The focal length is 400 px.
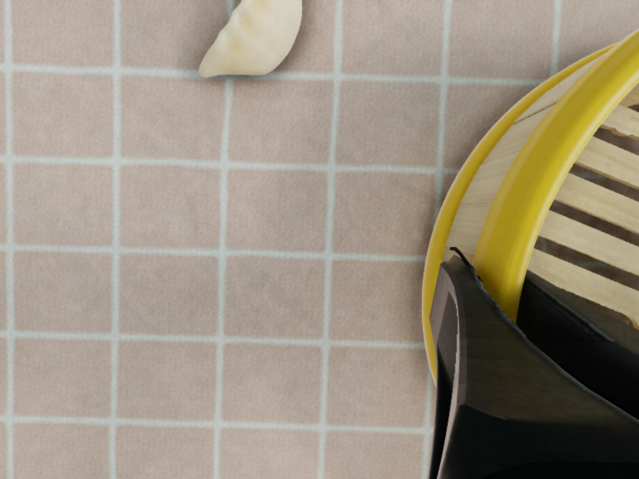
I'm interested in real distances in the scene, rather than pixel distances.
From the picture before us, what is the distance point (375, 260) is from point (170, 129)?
0.351ft

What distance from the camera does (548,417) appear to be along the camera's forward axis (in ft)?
0.16

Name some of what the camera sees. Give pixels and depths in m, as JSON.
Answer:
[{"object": "white dumpling", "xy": [255, 49], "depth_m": 0.153}]

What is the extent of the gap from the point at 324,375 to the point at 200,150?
11.4 centimetres

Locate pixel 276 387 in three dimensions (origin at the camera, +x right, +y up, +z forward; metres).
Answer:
(-0.019, -0.067, 0.178)

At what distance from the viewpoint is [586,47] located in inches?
6.70

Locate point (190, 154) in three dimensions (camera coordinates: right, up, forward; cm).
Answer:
(-5.6, 3.7, 17.4)

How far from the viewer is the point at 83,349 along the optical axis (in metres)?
0.18

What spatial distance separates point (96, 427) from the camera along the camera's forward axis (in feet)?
0.59

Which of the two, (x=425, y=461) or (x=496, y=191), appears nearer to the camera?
(x=496, y=191)

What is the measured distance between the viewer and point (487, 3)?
169 mm

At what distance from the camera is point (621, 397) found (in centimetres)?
7.0

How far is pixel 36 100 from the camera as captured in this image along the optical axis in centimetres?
17.3

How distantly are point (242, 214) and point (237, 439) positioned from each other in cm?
10.2

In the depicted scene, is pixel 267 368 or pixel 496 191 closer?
pixel 496 191

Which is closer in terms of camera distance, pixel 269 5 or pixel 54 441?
pixel 269 5

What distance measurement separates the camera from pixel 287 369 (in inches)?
7.01

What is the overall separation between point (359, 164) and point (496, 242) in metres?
0.08
